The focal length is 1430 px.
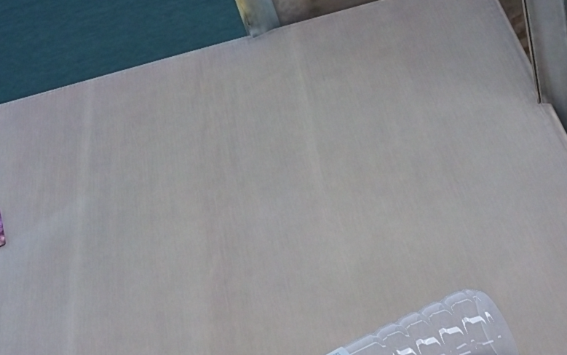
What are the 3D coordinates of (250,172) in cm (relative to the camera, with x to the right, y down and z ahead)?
(-2.4, -0.4, 104.0)

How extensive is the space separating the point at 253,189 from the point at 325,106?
10.8 cm

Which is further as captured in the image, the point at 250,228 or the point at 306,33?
the point at 306,33

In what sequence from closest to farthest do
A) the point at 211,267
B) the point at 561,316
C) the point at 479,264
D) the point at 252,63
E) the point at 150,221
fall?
the point at 561,316 → the point at 479,264 → the point at 211,267 → the point at 150,221 → the point at 252,63

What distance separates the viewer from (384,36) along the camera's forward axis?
45.63 inches

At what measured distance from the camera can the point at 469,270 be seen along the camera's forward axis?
2.874 feet

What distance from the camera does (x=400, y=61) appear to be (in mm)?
1117

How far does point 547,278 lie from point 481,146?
161 millimetres

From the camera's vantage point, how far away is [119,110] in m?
1.173

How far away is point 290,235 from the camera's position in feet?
3.149

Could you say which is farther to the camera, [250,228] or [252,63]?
[252,63]

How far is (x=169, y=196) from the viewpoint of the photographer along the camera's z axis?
3.417 feet

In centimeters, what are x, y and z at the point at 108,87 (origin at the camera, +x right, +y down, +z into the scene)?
(-14.7, -7.6, 121.3)

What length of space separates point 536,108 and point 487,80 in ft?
0.203

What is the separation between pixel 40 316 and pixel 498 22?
0.428 metres

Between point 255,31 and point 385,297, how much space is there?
40.2 cm

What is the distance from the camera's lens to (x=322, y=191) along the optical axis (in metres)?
0.994

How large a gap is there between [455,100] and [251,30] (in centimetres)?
23.7

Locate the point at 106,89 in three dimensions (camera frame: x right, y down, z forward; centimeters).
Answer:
(-14.8, -7.4, 121.1)

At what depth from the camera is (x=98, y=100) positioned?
119.7 cm

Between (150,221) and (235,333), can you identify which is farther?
(150,221)

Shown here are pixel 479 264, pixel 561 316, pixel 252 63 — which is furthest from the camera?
pixel 252 63

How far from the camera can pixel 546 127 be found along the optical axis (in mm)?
985
